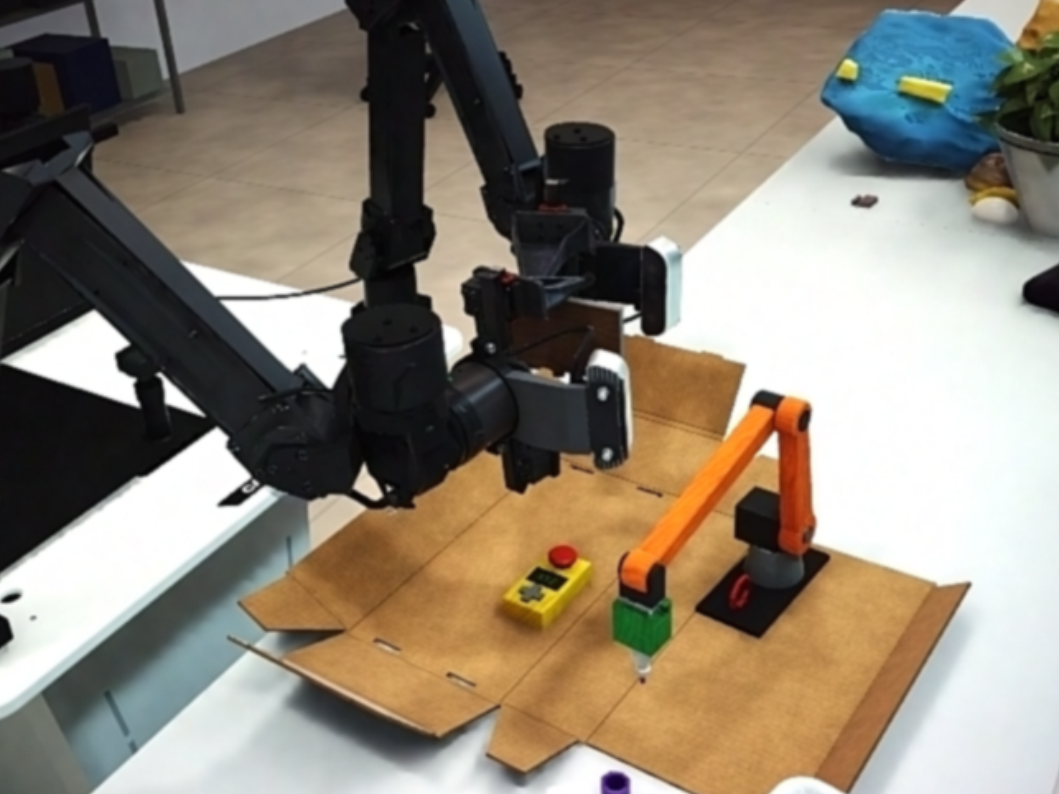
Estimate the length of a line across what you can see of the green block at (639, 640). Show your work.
Physical size: about 3.6 cm
Edge pixels: (612, 640), (668, 640)
Apparent size = 668 - 612 = 56 px
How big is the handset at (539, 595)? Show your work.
Physical size: about 6.9 cm
Edge pixels: (517, 619), (577, 558)
Apparent size = sqrt((577 - 517)^2 + (619 - 558)^2) = 86 px
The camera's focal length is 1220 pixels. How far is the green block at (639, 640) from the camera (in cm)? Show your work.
Depth = focal length * physical size / apparent size = 1220 * 3.6 / 56 = 78.4 cm
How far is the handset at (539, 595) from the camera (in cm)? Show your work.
Depth = focal length * physical size / apparent size = 1220 * 6.9 / 86 = 97.9 cm
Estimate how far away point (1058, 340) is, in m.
1.24
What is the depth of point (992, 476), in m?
1.05
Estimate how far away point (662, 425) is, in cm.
111.1
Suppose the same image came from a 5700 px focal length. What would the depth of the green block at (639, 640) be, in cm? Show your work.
Depth = focal length * physical size / apparent size = 5700 * 3.6 / 56 = 366.4 cm
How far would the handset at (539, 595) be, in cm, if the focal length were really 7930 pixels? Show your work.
Depth = focal length * physical size / apparent size = 7930 * 6.9 / 86 = 636.2 cm
